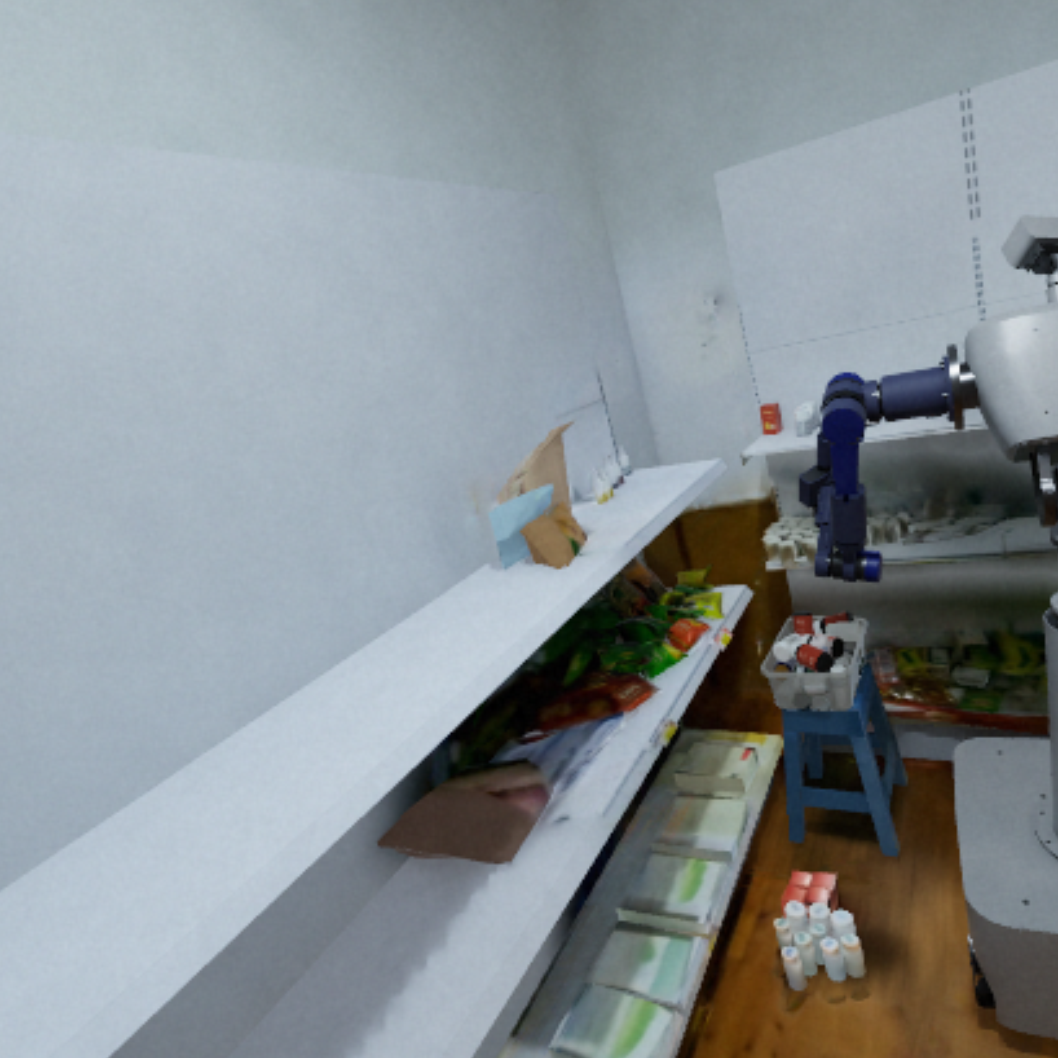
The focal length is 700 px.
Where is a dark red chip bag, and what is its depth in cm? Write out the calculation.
Location: (575, 710)
Opposite edges: (540, 708), (654, 683)
Apparent span = √((654 - 540)² + (708 - 683)²) = 117 px
Actual span ≈ 27.9 cm
Distance = focal length × actual span / apparent span = 700 × 27.9 / 117 = 166.9 cm
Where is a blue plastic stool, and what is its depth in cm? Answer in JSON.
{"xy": [805, 723], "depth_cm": 193.0}
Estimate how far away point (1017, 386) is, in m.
1.240
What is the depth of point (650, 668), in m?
1.720
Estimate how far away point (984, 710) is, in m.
2.134
